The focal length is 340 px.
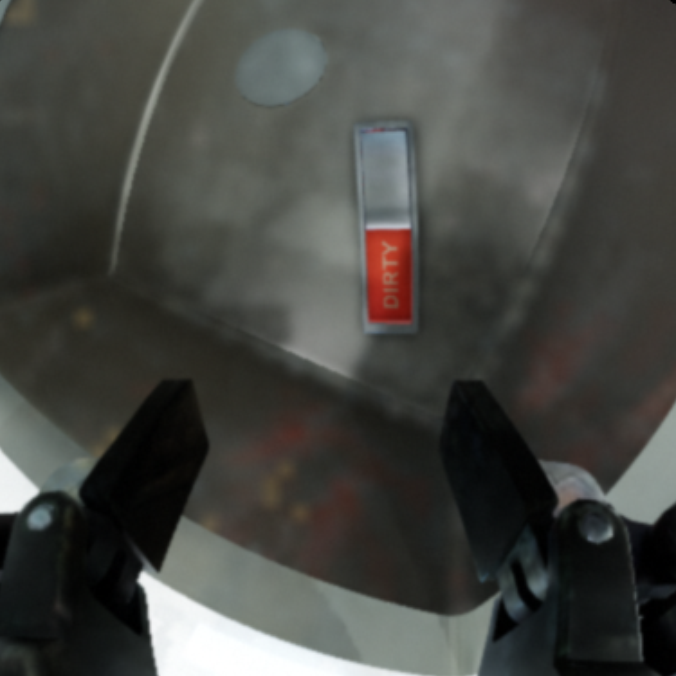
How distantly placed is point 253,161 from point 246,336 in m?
0.166

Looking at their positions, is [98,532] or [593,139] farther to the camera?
[593,139]

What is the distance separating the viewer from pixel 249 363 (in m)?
0.297

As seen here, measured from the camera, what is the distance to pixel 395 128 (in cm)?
23.4

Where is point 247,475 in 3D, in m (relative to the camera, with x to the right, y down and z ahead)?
(-0.053, 0.080, 0.183)

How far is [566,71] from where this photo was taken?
0.609ft

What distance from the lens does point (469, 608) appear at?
13.1 cm

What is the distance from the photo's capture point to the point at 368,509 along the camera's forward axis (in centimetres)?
19.1

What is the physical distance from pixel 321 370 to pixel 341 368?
19 mm

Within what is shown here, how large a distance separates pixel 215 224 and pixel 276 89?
139 mm

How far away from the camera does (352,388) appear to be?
31.5 cm

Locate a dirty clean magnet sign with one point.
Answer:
(395, 289)

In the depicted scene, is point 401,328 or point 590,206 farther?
point 401,328

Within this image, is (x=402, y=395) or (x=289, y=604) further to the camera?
(x=402, y=395)

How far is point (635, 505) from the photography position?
7.5 cm

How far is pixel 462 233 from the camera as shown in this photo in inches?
10.10

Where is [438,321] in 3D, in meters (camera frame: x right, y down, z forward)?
(0.087, -0.015, 0.283)

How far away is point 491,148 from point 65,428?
36.0 cm
